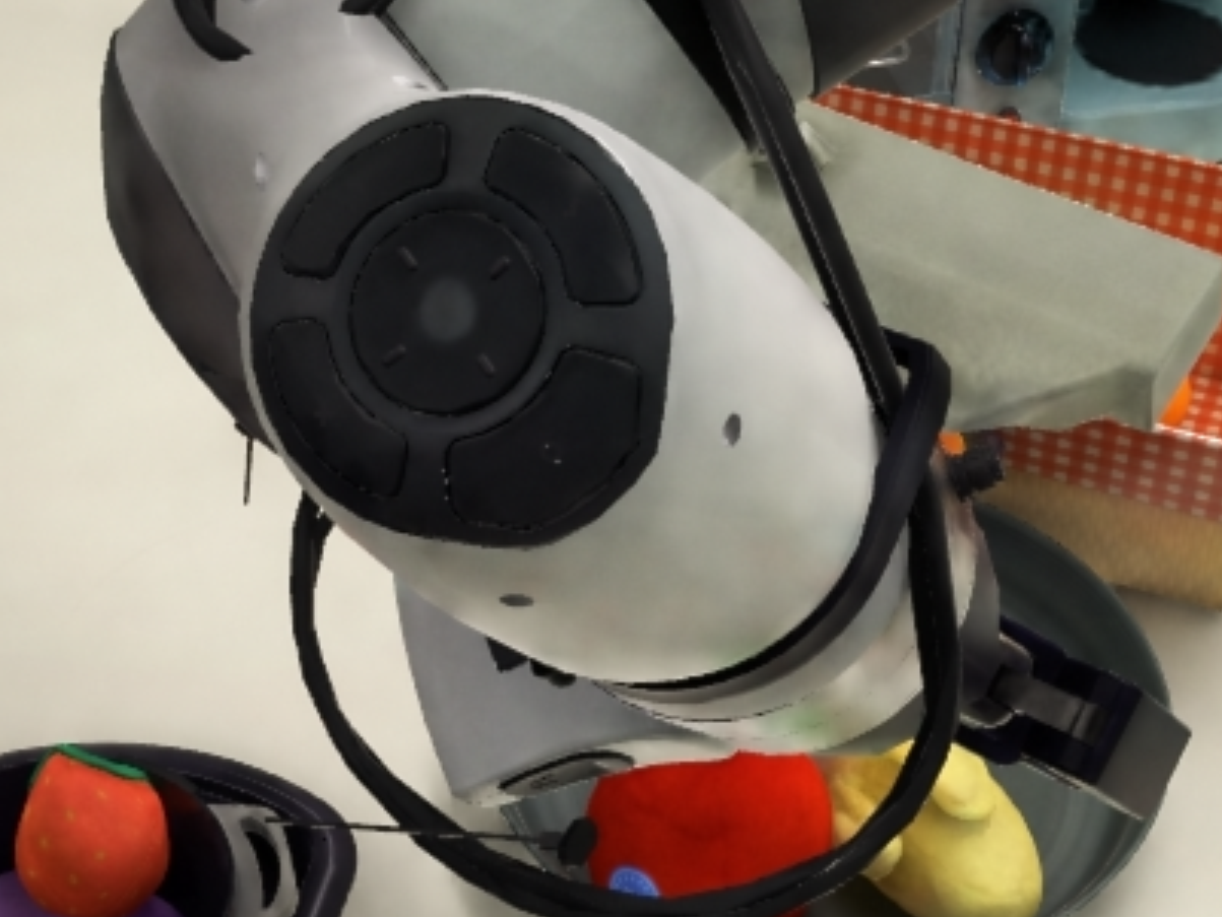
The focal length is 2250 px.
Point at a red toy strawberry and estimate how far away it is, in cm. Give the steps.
Pixel: (68, 842)
Edges: (21, 816), (167, 864)
Size in the image = √((167 - 21)² + (864 - 816)²) = 154 px
Physical size ≈ 4.6 cm
Distance = focal length × physical size / size in the image = 2250 × 4.6 / 154 = 67.2 cm
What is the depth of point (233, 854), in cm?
70.4
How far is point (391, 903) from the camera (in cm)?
78.8
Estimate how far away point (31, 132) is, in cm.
112.3
